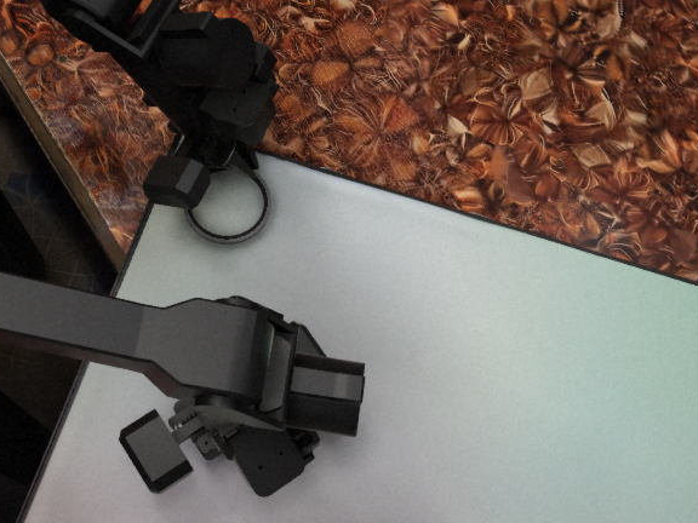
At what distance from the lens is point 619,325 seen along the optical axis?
0.935 m

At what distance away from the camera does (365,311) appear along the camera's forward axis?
91.0 centimetres

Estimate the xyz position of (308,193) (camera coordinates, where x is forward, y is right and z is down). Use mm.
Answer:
(950, -43, -73)

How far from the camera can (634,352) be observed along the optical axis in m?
0.926

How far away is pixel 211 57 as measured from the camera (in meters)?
0.720

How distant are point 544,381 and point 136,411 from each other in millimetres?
405

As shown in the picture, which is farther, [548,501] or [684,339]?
[684,339]

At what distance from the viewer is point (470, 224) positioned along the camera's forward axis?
95.7 centimetres

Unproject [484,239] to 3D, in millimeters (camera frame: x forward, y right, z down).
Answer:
(953, 143, -24)

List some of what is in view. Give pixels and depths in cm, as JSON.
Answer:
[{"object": "dark grey ring", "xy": [201, 231], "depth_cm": 90.5}]

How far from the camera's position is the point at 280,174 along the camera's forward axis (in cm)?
95.4

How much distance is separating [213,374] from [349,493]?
12.43 inches

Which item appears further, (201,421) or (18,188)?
(18,188)

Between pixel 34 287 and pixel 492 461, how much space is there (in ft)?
1.615

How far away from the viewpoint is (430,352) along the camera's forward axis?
0.902 metres

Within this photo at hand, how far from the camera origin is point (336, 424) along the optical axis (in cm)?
66.0

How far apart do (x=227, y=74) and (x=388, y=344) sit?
32.2 cm

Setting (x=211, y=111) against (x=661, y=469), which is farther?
(x=661, y=469)
